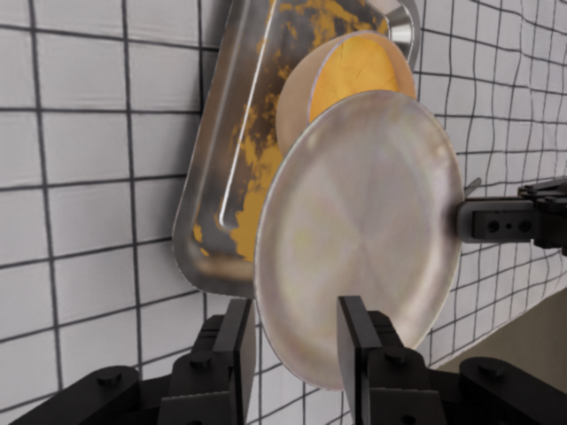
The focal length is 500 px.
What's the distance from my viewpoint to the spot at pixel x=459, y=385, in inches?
4.1 inches.
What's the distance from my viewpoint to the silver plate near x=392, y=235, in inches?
10.0 inches.
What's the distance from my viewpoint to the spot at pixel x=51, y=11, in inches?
9.8 inches.
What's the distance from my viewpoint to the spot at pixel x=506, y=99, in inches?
22.8 inches.
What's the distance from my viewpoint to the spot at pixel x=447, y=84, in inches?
19.3 inches.
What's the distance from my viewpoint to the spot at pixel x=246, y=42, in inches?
12.8 inches.
